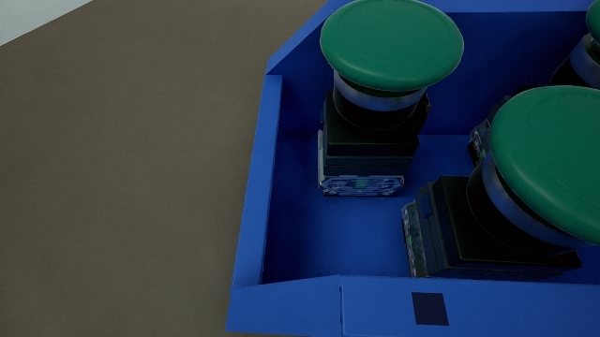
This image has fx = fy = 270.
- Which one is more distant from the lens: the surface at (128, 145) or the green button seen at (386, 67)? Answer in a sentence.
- The surface at (128, 145) lies farther out.
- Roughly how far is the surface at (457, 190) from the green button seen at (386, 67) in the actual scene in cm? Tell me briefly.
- Estimated: 4.7cm.
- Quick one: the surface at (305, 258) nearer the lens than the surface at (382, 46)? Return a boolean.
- False
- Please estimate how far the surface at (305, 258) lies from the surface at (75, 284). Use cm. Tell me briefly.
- roughly 10.5cm
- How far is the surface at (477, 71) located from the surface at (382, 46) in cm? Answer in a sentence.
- They're about 7.1cm apart.
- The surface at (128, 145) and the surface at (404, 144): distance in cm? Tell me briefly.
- Straight line: 15.5cm.
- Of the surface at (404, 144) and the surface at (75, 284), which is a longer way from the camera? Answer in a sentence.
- The surface at (75, 284) is further.
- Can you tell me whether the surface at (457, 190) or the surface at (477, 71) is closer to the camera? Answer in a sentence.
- The nearer one is the surface at (457, 190).
